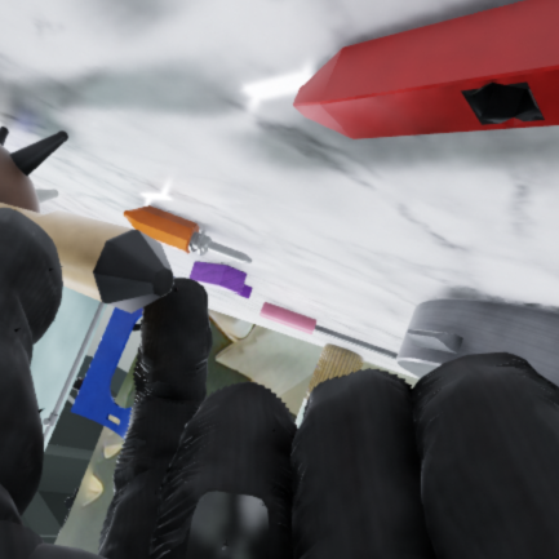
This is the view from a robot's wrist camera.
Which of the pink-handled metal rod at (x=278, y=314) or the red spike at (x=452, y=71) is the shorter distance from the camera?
The red spike
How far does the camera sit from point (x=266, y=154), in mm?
~128 mm
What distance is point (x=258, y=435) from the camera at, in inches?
~2.5 in
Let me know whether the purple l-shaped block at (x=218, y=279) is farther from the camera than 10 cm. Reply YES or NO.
YES
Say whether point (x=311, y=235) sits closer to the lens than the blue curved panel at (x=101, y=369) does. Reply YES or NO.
YES
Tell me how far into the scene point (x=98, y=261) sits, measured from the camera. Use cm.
~10.2 cm
